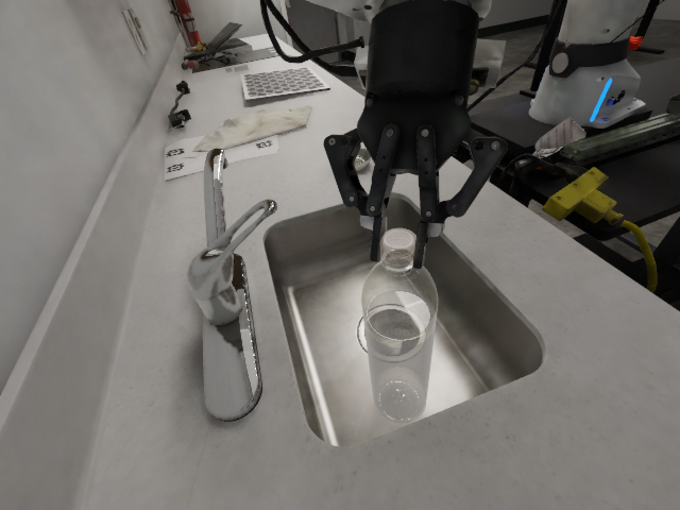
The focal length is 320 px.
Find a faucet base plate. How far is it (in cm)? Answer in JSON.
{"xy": [226, 361], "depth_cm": 34.9}
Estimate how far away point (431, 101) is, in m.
0.225
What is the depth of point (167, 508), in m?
0.270
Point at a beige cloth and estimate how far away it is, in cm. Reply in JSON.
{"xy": [239, 132], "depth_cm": 88.9}
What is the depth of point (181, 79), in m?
1.557
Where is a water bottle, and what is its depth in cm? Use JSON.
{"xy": [397, 396], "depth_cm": 36.9}
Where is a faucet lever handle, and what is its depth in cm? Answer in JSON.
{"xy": [203, 275], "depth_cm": 33.6}
